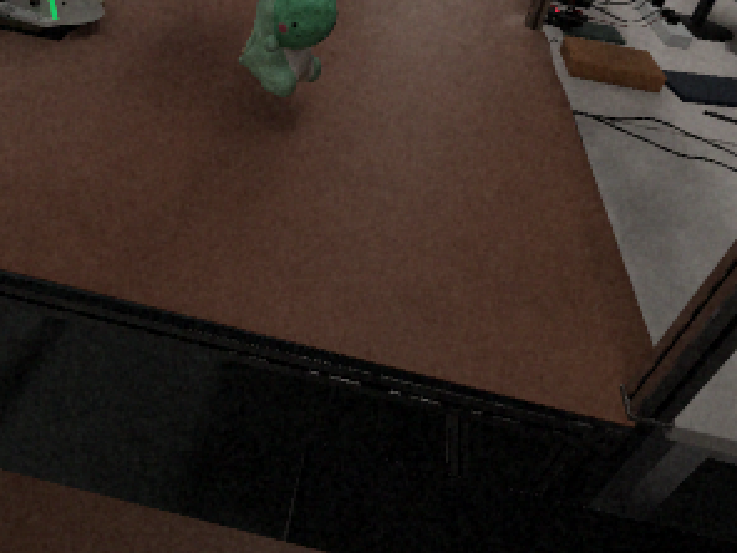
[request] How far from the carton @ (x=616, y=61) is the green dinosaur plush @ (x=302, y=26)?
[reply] 86.5 cm
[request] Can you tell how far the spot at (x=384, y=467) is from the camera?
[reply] 69.0 cm
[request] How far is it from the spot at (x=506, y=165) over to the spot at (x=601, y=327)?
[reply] 36.1 cm
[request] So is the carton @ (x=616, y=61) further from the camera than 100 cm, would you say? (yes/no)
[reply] yes
